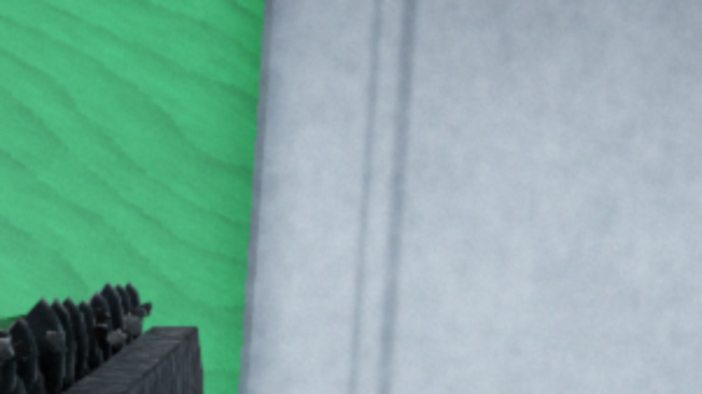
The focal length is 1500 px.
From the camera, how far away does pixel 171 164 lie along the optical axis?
0.653 ft

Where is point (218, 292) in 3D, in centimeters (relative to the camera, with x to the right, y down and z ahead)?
(-1.8, 1.3, 20.1)

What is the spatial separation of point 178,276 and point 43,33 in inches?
1.41

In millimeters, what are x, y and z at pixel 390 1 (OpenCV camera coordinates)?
(5, -26, 197)

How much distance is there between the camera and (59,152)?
0.645ft

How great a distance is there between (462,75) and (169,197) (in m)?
0.042

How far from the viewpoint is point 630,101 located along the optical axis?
200 mm

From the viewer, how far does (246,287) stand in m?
0.199

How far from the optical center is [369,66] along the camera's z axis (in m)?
0.197

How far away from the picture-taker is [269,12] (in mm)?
197

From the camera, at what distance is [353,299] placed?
19.8cm

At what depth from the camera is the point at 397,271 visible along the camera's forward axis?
7.81 inches

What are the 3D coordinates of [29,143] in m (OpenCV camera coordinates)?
(-0.041, -0.007, 0.196)

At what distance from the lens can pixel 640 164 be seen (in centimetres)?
20.0
